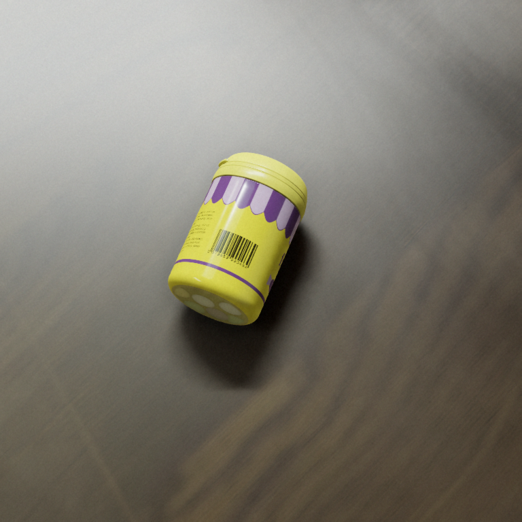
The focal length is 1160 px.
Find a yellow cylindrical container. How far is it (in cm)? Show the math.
Position in the image: (248, 253)
Edge pixels: (205, 316), (274, 159)
Size in the image = √((274 − 205)² + (316 − 159)²) = 171 px
Physical size ≈ 10.1 cm
Distance = focal length × physical size ÷ size in the image = 1160 × 10.1 ÷ 171 = 68.5 cm
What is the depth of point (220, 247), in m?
0.661
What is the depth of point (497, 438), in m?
0.683
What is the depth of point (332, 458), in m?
0.677
